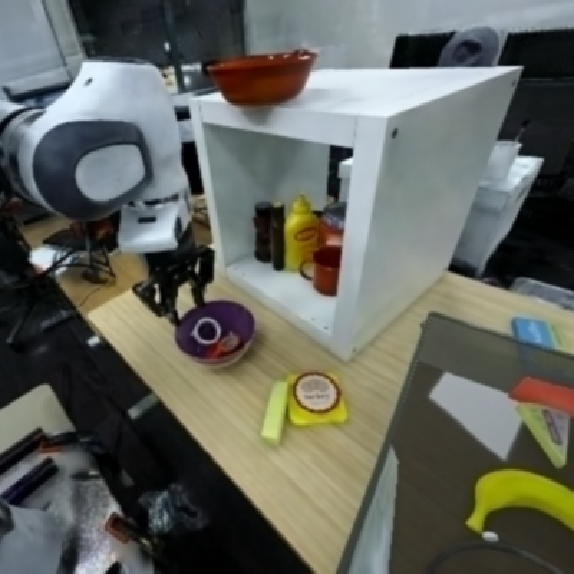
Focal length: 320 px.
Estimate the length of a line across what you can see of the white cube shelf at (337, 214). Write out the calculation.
True size: about 54.8 cm
Edge pixels: (212, 237), (477, 190)
Size in pixels = sqrt((477 - 212)^2 + (237 - 190)^2) = 269 px
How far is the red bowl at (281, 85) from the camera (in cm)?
43.9
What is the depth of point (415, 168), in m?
0.42
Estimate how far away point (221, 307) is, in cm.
66.9
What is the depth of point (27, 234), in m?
1.48
